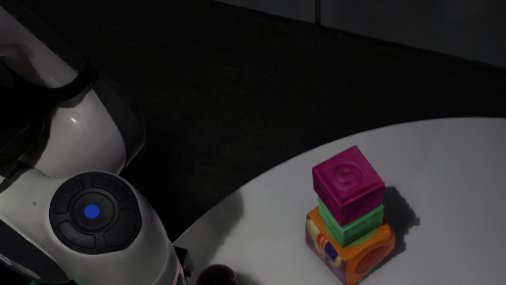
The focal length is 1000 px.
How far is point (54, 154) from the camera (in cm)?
83.4
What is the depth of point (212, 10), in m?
2.211
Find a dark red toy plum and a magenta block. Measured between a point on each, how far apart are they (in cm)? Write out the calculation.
Dark red toy plum: at (215, 280), depth ≈ 114.1 cm
Magenta block: at (352, 191), depth ≈ 104.4 cm
Difference across the image ≈ 18.4 cm
Depth difference = 114.1 − 104.4 = 9.7 cm
Straight-line distance = √(difference across the image² + depth difference²) = √(18.4² + 9.7²) = 20.8 cm
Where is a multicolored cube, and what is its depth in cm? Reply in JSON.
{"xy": [367, 246], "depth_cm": 113.0}
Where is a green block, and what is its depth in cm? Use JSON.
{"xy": [366, 226], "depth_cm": 112.4}
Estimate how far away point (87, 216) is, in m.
0.774
